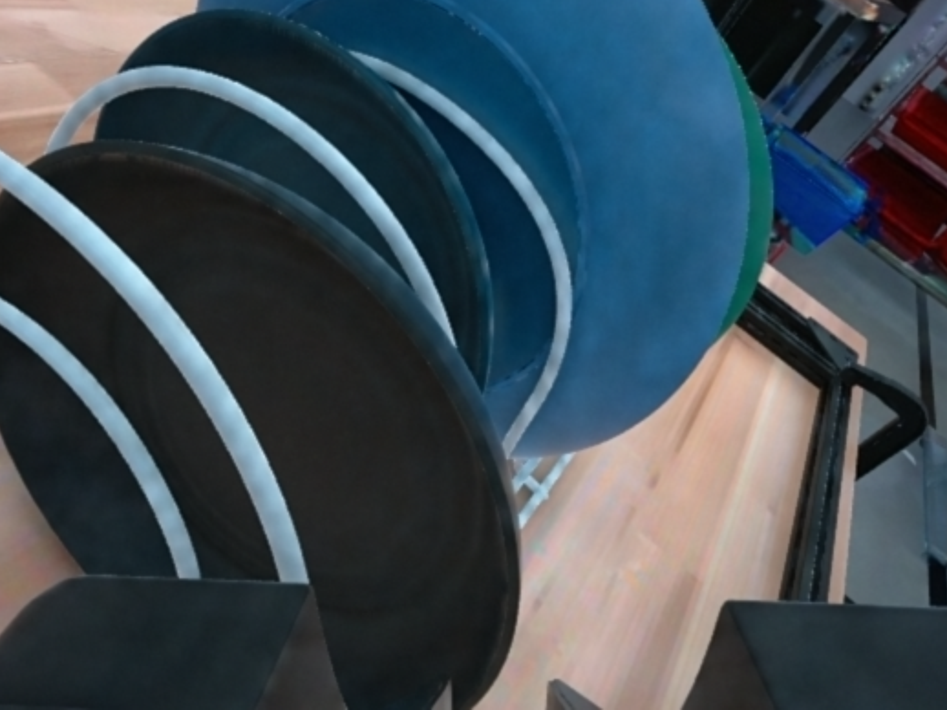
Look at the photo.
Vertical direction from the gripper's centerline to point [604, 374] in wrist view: up
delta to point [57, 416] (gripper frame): left: 16 cm; up: 1 cm; forward: 10 cm
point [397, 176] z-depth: 25 cm
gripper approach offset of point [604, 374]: 13 cm
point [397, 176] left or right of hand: left
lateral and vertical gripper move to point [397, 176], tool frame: left: 4 cm; up: 9 cm
